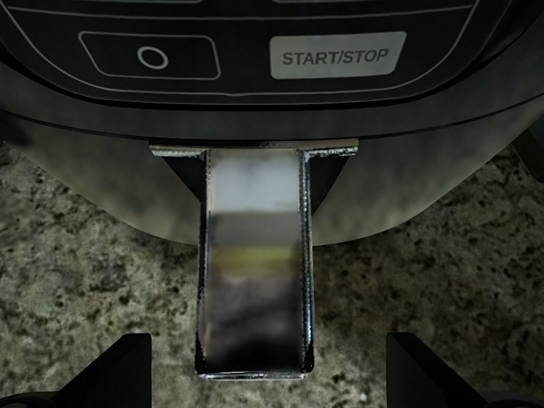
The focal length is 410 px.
The distance from the camera to the point at (97, 146) is 0.107 m.
Ranking the point at (173, 78) and the point at (519, 176) by depth, the farther comes out as the point at (519, 176).
Measured from the camera, the point at (501, 15) is 0.068 m away.
The distance from the point at (519, 176) to the point at (515, 337) is 0.108 m.
As far as I can tell, the point at (520, 288) is 0.255 m from the camera.
The camera is separated from the point at (58, 115) by 0.095 m.
Seen from the camera, the point at (515, 337) lies at a depth of 0.246 m.
